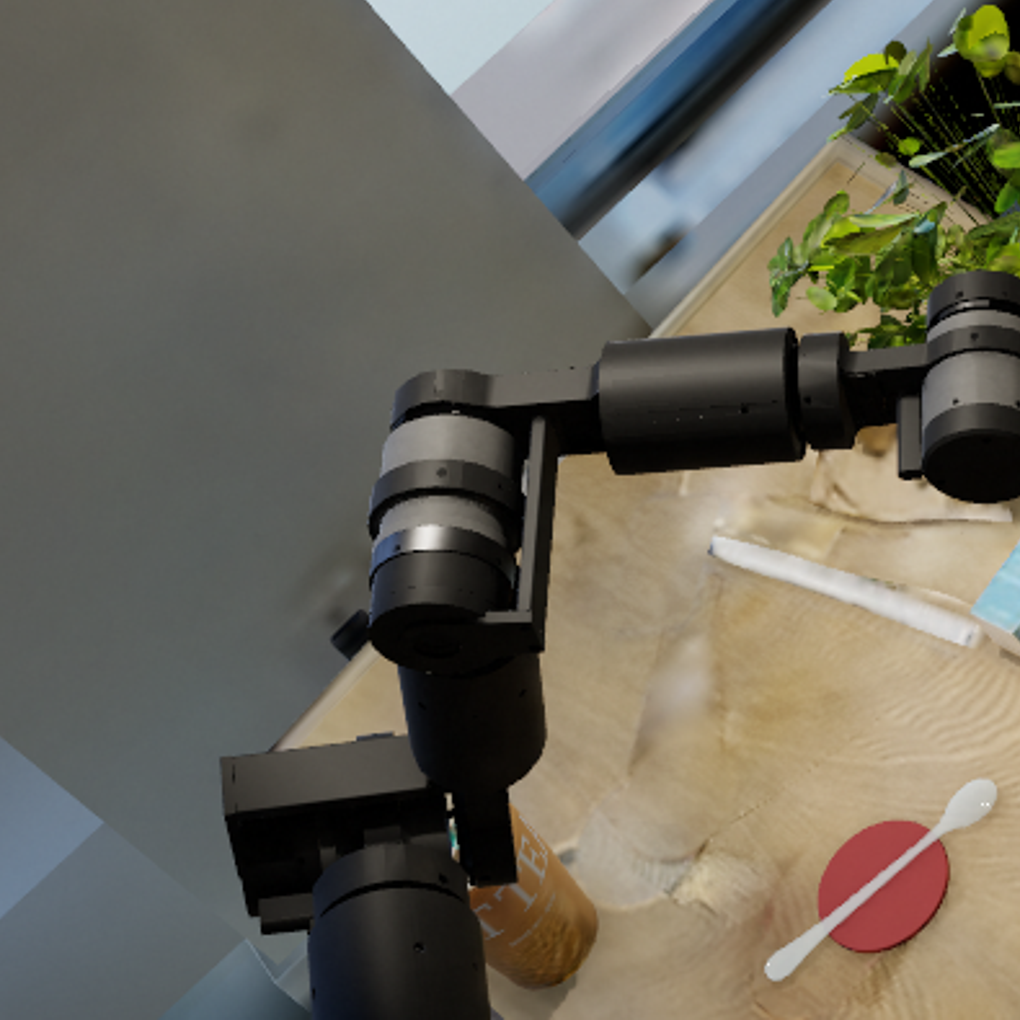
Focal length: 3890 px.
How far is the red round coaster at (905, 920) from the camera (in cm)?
232.8
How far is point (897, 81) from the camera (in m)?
2.354
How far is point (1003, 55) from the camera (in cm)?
236.8
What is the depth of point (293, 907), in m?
2.086
